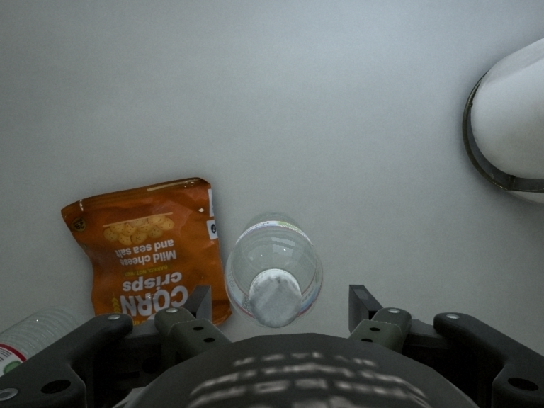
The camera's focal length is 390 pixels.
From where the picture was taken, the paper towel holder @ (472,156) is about 0.380 meters away.
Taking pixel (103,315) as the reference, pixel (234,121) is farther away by 0.257 meters.
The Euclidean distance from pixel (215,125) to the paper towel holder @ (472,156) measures 0.251 meters.
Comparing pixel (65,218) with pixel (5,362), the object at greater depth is pixel (65,218).
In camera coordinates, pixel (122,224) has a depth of 0.366 meters.
